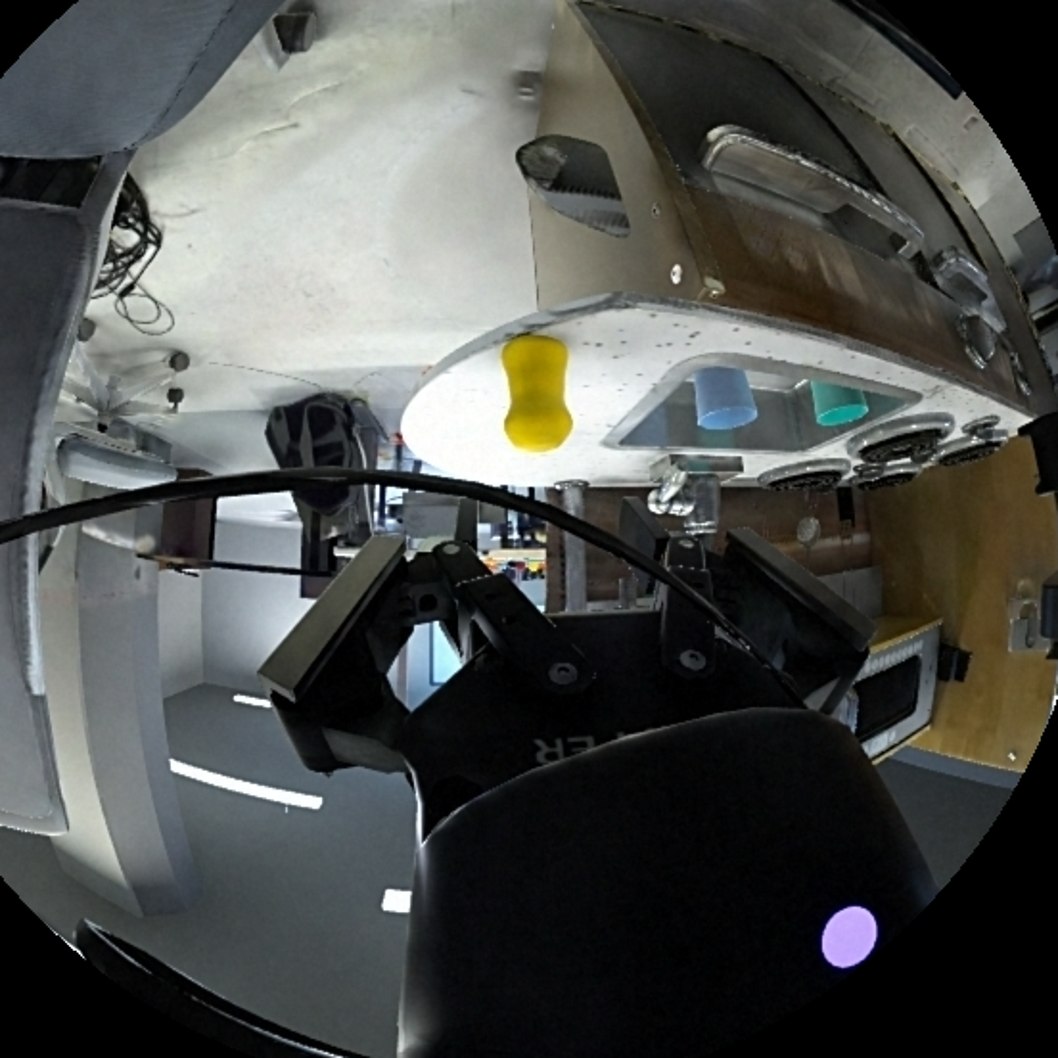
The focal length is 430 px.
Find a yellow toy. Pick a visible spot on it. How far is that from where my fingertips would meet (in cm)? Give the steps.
Where the fingertips would meet: at (548, 511), depth ≈ 16.9 cm
Yellow toy: at (531, 407), depth ≈ 18.0 cm
Forward = object depth - fingertip depth = 18.0 - 16.9 = 1.1 cm
Right of the fingertips ≈ -0.5 cm
Down from the fingertips ≈ -4.4 cm
Distance = √(forward² + right² + down²) = √(1.1² + (-0.5)² + (-4.4)²) = 4.6 cm
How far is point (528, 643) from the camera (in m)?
0.077
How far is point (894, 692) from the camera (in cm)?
33.6
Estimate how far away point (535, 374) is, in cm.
18.5
